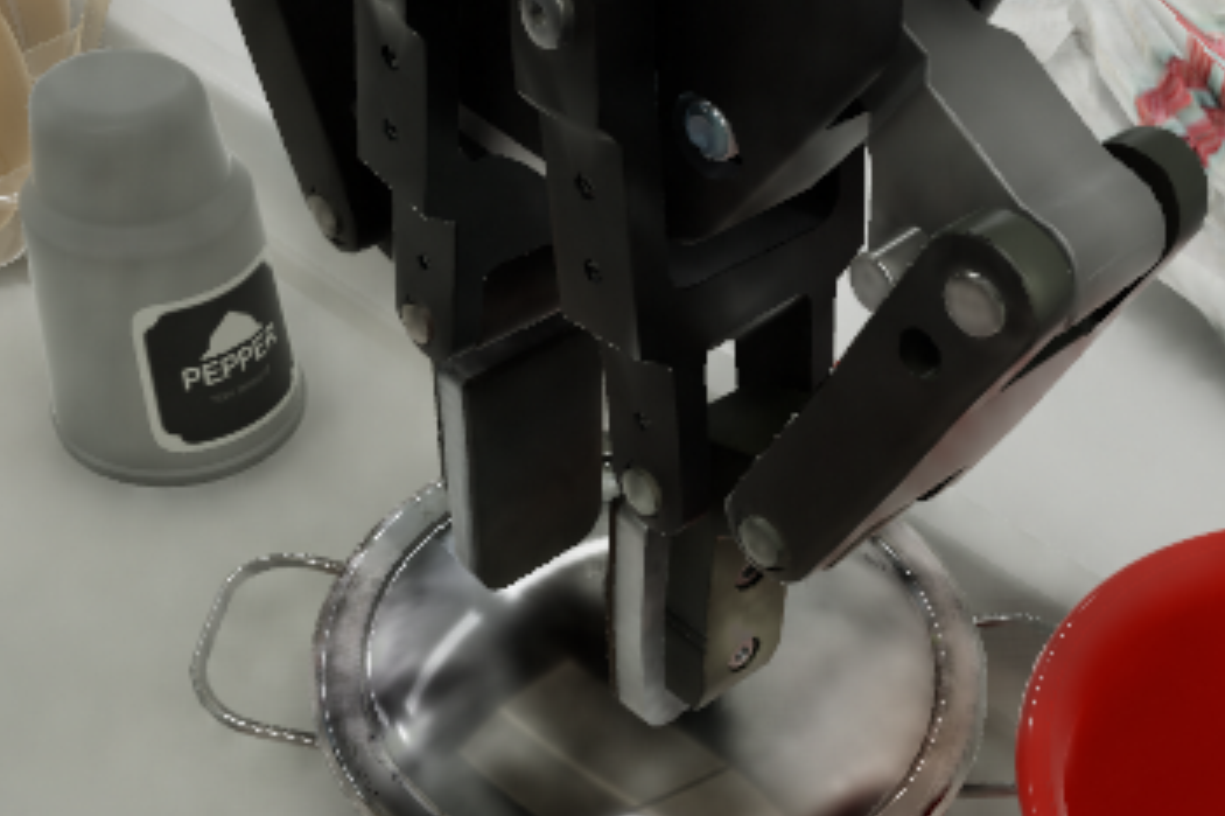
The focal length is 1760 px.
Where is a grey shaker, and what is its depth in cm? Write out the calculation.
Pixel: (218, 393)
Edges: (108, 49), (195, 484)
Size in the image = √((195 - 108)² + (484 - 49)²) = 444 px
Actual size ≈ 7.8 cm
Distance = focal length · actual size / size in the image = 1760 · 7.8 / 444 = 30.9 cm
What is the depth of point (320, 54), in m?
0.210
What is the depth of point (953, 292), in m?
0.147
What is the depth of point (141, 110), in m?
0.288
